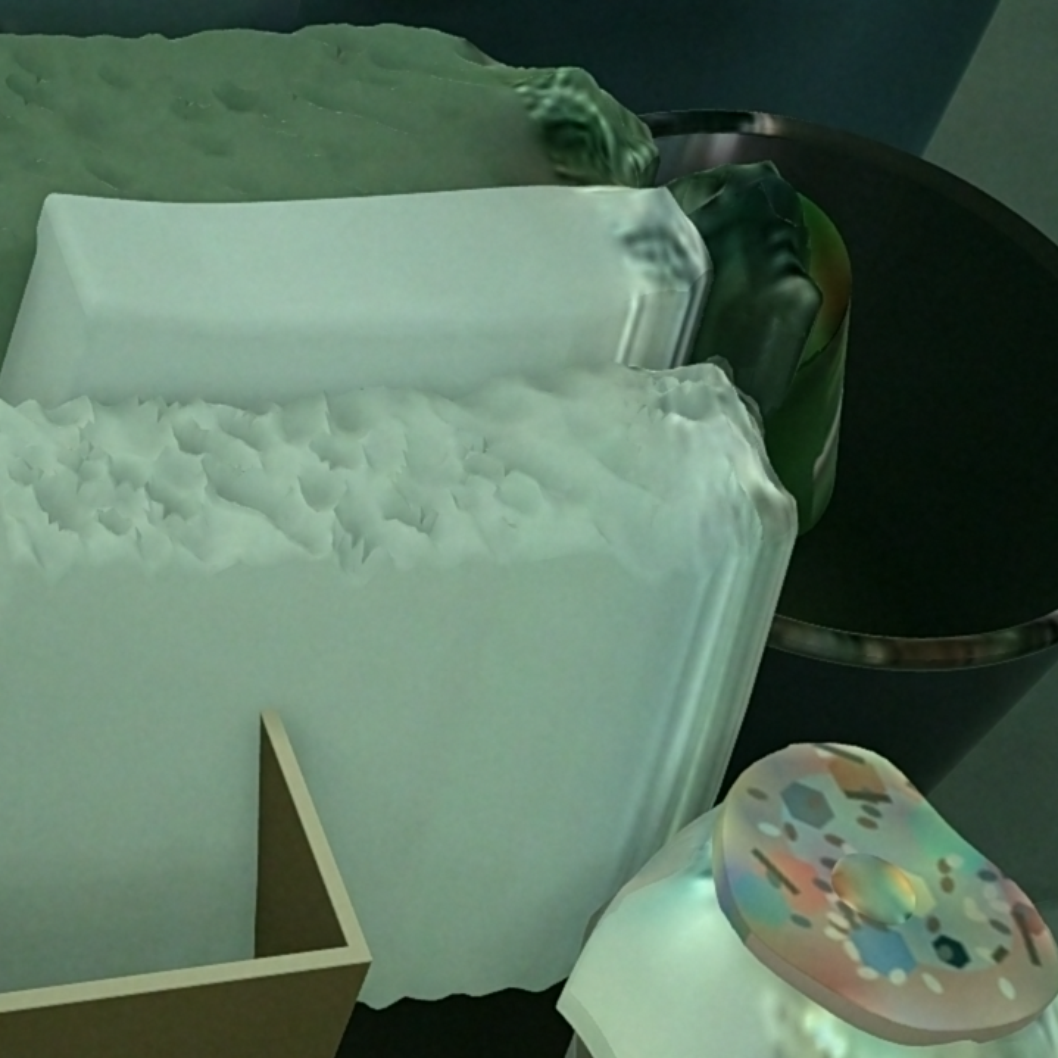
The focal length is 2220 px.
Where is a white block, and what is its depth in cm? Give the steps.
Pixel: (292, 328)
Edges: (20, 303), (709, 293)
Apparent size = sqrt((709 - 20)^2 + (303 - 293)^2) = 689 px
Real size ≈ 21.6 cm
Distance = focal length * real size / apparent size = 2220 * 21.6 / 689 = 69.6 cm
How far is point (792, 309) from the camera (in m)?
0.754
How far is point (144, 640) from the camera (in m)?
0.643
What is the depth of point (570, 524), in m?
0.661
